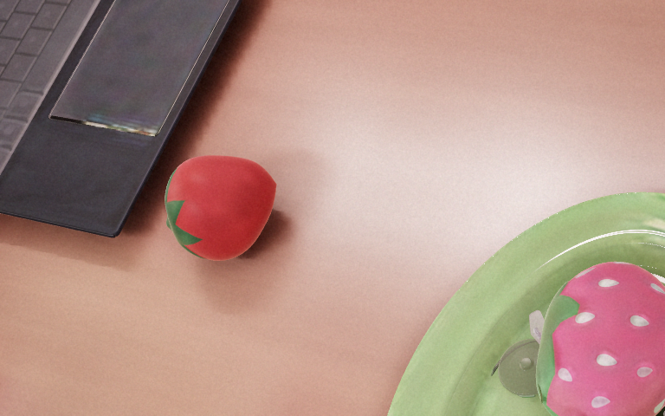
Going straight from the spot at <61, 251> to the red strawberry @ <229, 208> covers 13cm.
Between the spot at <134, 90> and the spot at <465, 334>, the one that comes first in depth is the spot at <465, 334>.
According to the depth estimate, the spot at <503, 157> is 71cm from the camera.
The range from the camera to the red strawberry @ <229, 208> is 70cm.
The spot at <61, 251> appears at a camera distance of 78cm.
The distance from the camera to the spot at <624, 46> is 72cm.
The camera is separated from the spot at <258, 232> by 72cm.
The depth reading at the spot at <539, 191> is 69cm.
